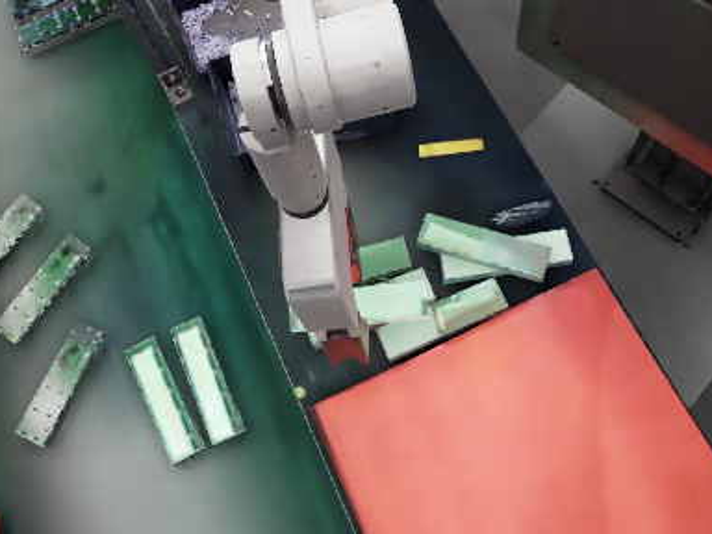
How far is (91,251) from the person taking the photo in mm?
1050

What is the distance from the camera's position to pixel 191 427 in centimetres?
94.7

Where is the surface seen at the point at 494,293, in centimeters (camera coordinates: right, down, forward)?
(17.1, 3.3, 96.3)

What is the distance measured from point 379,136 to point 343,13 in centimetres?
59.9

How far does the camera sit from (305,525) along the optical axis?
0.911 meters

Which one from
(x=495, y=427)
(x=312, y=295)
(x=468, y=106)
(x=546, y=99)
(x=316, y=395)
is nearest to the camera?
(x=312, y=295)

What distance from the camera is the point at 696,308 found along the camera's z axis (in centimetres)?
129.4

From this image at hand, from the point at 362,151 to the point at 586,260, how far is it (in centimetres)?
33.4

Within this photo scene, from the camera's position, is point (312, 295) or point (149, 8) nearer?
point (312, 295)

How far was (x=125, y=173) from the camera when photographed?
1.104 m

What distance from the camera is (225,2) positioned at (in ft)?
3.857

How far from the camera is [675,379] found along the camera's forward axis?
1.259 metres

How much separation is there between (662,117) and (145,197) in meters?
0.685

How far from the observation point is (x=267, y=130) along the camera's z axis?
485 millimetres

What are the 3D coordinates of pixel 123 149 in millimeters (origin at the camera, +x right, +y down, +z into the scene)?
(-338, -171, 1118)

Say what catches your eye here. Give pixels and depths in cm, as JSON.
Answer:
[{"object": "circuit board", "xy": [50, 401], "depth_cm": 97.5}, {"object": "grey metal upright post", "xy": [162, 56], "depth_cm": 108.9}]

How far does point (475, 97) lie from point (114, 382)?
0.623m
